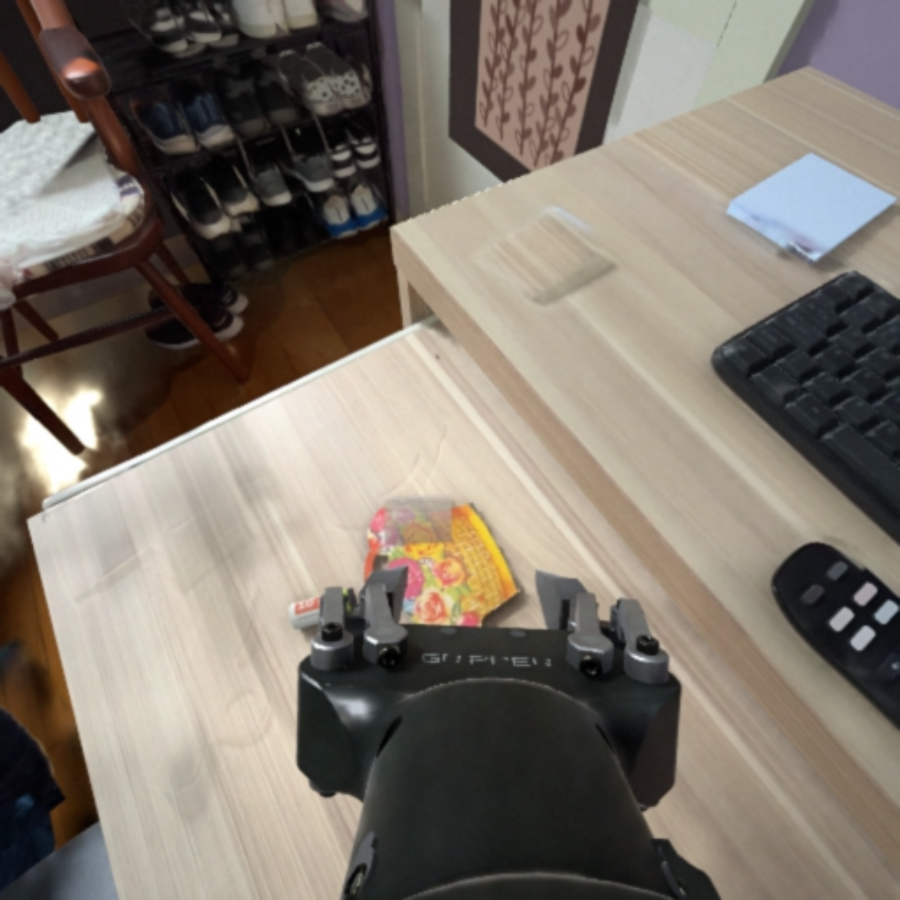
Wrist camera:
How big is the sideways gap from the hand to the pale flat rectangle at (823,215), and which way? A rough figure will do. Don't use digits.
right twenty-seven centimetres
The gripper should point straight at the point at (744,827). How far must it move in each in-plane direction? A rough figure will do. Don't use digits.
right fifteen centimetres / down fourteen centimetres
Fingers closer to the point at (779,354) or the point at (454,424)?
the point at (454,424)
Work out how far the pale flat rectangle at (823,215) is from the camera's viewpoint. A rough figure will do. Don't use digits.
thirty-five centimetres
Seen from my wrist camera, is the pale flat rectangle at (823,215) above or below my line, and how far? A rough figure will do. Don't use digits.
up twenty-three centimetres
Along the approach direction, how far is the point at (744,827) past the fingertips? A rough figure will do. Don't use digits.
one centimetre
